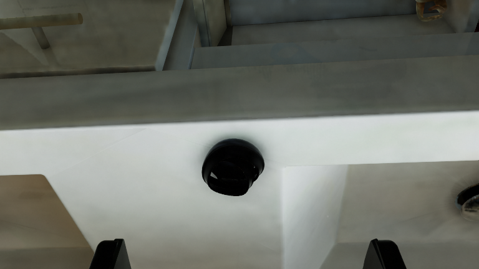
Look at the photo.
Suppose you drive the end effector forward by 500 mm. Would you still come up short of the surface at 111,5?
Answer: no
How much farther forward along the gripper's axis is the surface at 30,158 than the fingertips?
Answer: 148 mm
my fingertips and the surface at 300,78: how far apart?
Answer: 197 mm
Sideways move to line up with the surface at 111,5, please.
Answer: 143 mm to the left
